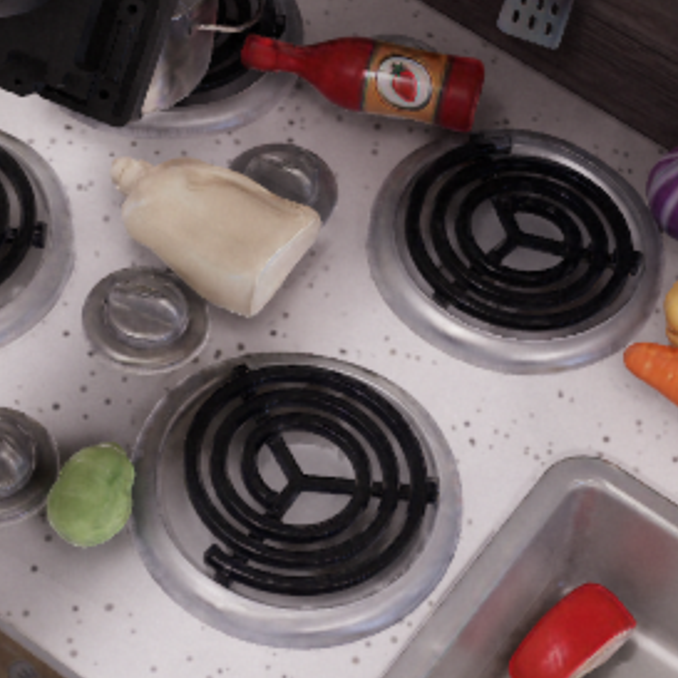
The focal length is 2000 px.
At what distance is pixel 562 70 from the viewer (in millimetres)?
962

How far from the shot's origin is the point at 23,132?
909 millimetres

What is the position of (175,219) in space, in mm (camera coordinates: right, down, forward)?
(-69, -50, 845)

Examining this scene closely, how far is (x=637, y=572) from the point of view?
0.855 m

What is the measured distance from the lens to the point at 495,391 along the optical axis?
85.8 cm

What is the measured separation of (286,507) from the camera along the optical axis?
0.801 metres

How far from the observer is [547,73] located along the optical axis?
970 mm

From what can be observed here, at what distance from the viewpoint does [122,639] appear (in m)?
0.770

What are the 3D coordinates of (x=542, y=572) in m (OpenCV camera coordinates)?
(0.087, 0.100, 0.856)

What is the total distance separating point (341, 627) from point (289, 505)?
0.056m

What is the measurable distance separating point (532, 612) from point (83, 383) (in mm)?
217

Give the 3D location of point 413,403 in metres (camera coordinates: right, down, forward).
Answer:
(0.031, 0.027, 0.837)

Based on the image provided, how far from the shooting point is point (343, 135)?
36.71 inches

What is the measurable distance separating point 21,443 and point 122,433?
0.142 ft

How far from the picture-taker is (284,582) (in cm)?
77.2
